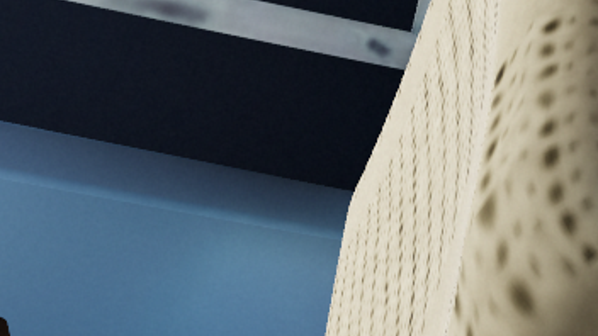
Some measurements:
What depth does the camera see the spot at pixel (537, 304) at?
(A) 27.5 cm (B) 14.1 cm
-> (B) 14.1 cm
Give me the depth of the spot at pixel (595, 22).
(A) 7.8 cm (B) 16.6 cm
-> (B) 16.6 cm
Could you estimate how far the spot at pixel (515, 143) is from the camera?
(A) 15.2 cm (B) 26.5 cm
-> (A) 15.2 cm
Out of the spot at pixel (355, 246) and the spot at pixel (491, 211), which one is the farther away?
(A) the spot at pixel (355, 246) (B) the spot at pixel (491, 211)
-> (A) the spot at pixel (355, 246)
